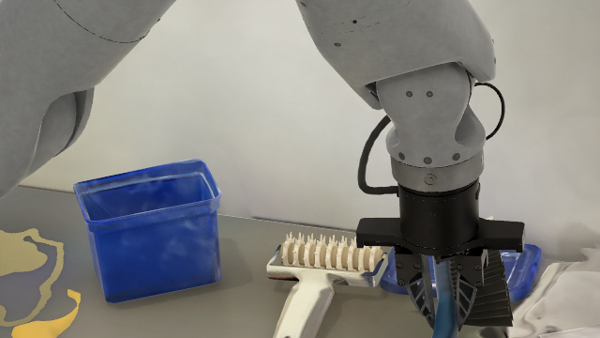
> Is the gap between the camera and the white spiked dough roller at (x=299, y=307) smaller than 0.9 m? Return a boolean.
False
> Compute the depth difference, the blue plastic tub at (x=175, y=238) minus point (x=431, y=147). Give it in meters.
Just about 0.41 m.
> Say the depth of point (x=465, y=100). Give it in meters.
1.32 m, roughly.
> is the camera less than 1 m away from point (x=512, y=256)
Return a boolean.
False
